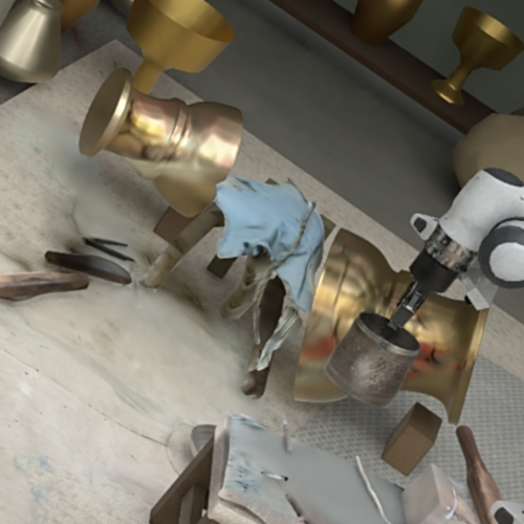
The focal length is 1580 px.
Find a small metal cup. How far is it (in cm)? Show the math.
Location: (373, 368)
Endpoints: (341, 339), (404, 379)
Span in pixels = sqrt((404 - 341)^2 + (379 - 339)^2) = 75 px
Real span: about 12.4 cm
Distance = focal length * real span / span in pixels = 1580 * 12.4 / 75 = 261.2 cm
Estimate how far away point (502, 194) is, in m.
2.554
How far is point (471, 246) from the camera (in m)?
2.598
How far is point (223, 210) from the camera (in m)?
3.209
